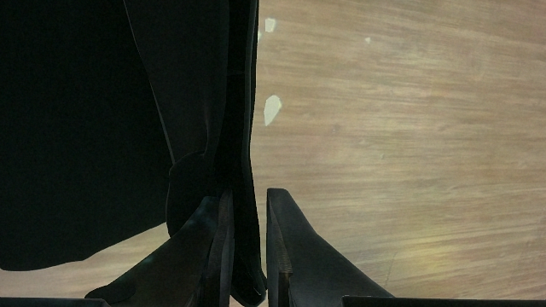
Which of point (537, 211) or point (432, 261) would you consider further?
point (537, 211)

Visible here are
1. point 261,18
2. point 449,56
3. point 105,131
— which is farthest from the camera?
point 449,56

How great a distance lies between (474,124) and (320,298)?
33.6 centimetres

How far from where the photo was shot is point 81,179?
0.216 meters

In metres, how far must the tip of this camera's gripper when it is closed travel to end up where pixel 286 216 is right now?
0.024

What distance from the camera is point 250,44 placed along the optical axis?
0.121m

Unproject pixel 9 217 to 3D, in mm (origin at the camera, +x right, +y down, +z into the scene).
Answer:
(-104, 25, 209)

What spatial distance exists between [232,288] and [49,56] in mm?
107

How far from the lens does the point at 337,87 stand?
1.015ft

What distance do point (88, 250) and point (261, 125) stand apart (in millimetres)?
111

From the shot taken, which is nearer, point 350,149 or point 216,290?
point 216,290

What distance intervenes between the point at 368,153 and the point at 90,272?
17.8 cm

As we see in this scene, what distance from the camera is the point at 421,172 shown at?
0.370m

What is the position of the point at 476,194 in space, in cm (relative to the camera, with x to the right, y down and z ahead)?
(15.7, 3.2, 41.0)

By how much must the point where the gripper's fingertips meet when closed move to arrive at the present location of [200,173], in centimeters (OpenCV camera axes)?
(-1.2, -0.3, -1.1)

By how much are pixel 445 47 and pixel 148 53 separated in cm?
24.5

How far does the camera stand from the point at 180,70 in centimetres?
13.7

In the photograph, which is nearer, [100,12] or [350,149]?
[100,12]

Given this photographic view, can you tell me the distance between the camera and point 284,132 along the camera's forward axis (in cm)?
30.0

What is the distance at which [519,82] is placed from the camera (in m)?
0.394

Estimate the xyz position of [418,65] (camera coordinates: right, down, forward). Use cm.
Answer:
(9.2, -5.6, 33.7)

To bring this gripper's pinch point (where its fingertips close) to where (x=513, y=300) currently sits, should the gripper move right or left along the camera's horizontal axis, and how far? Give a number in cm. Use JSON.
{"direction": "right", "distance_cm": 2.3}

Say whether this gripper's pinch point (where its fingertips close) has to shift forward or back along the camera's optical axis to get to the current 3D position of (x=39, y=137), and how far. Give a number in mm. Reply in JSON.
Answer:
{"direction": "forward", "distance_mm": 56}

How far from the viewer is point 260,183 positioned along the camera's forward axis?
11.91 inches

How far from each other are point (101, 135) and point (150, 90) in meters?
0.027

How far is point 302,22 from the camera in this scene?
284mm

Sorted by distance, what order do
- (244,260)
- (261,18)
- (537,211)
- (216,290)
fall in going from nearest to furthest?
(216,290) → (244,260) → (261,18) → (537,211)
